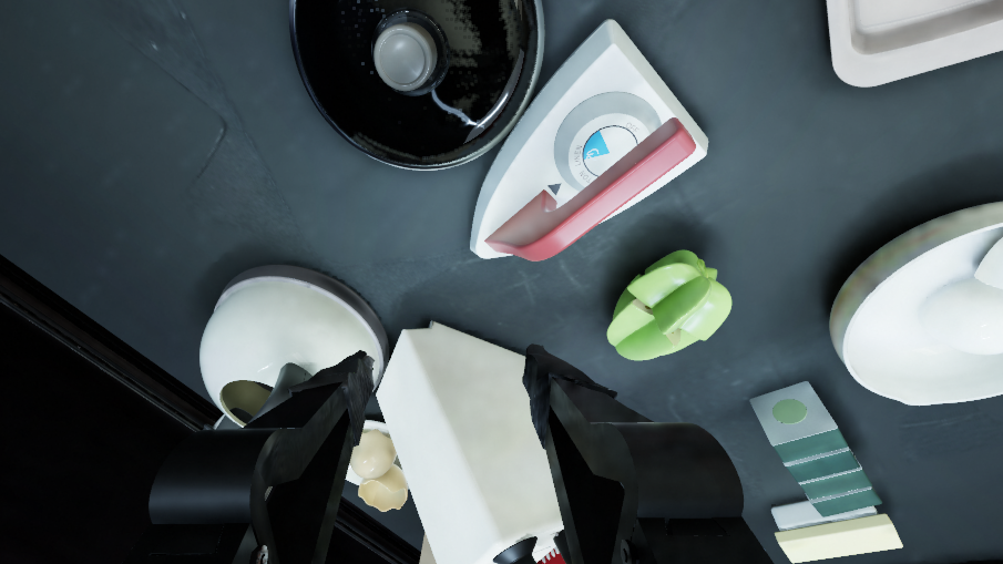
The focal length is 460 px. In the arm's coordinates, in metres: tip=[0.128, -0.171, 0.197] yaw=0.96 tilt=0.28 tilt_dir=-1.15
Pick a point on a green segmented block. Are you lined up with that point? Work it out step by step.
Green segmented block: pixel (820, 485)
Spot straight below the gripper: (478, 220)
Error right in the picture ≈ 0.233 m
Error up in the picture ≈ -0.167 m
Picture right, in the arm's axes = (cos(yaw), sin(yaw)) = (cos(0.96), sin(0.96)) = (0.574, 0.819)
Picture up, in the arm's axes = (-sin(yaw), cos(yaw)) = (-0.819, 0.574)
Move = error right × picture right + error up × picture up = 0.233 × (0.574, 0.819) + (-0.167) × (-0.819, 0.574) = (0.271, 0.095) m
Target = tip + move = (0.128, -0.171) + (0.271, 0.095) = (0.399, -0.076) m
Length of the move = √(0.271² + 0.095²) = 0.287 m
Lined up (within 0.02 m)? 0.287 ≥ 0.02, so no
